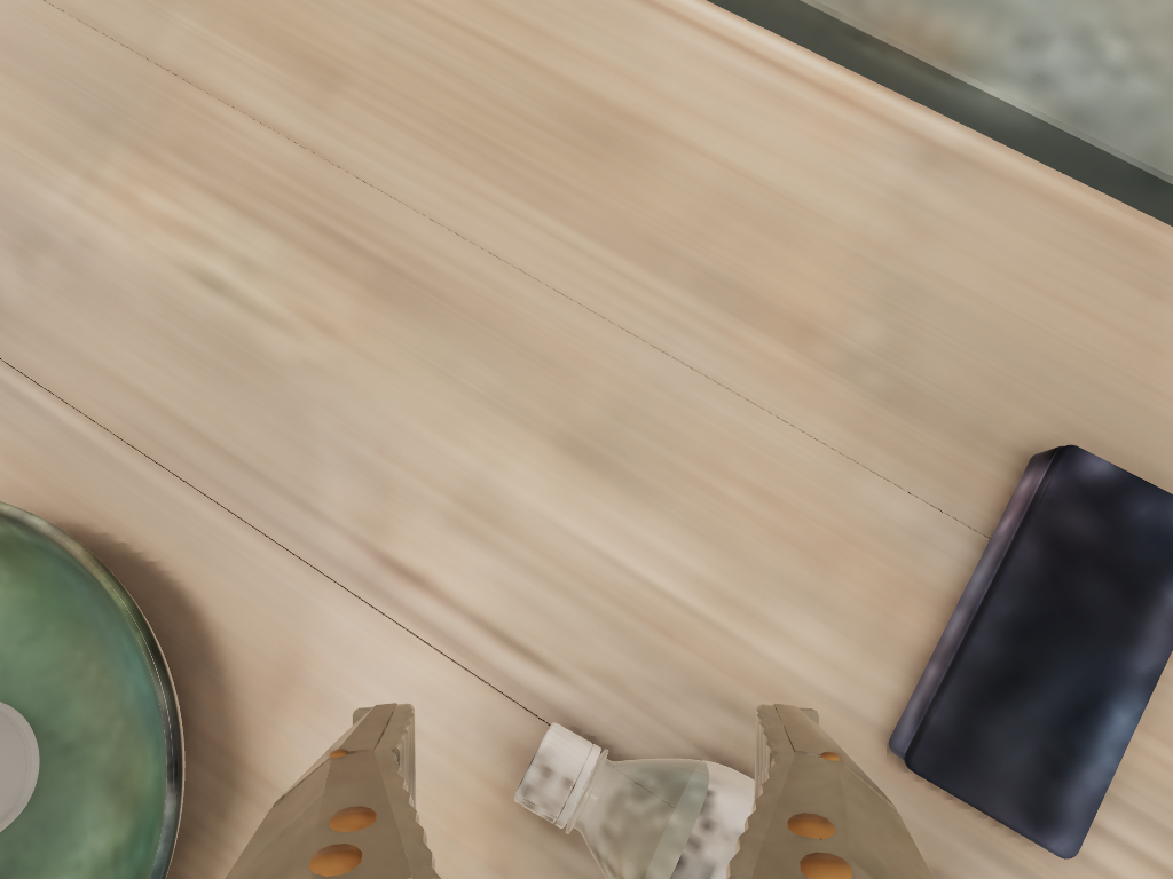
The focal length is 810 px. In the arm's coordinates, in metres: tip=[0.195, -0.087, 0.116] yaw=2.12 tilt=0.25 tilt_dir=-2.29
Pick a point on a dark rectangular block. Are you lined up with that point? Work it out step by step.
Dark rectangular block: pixel (1048, 646)
Going straight down, the gripper lands at: (610, 687)
Gap right in the picture ≈ 0.151 m
Gap up in the picture ≈ 0.018 m
Picture right, in the arm's axes = (cos(yaw), sin(yaw)) = (cos(2.12), sin(2.12)) = (-0.522, 0.853)
Picture up, in the arm's axes = (-sin(yaw), cos(yaw)) = (-0.853, -0.522)
Move = gap right × picture right + gap up × picture up = 0.151 × (-0.522, 0.853) + 0.018 × (-0.853, -0.522) = (-0.094, 0.119) m
Goal = tip + move = (0.195, -0.087) + (-0.094, 0.119) = (0.101, 0.032) m
Distance to move = √((-0.094)² + 0.119²) = 0.152 m
Lined up (within 0.02 m)? 0.152 ≥ 0.02, so no
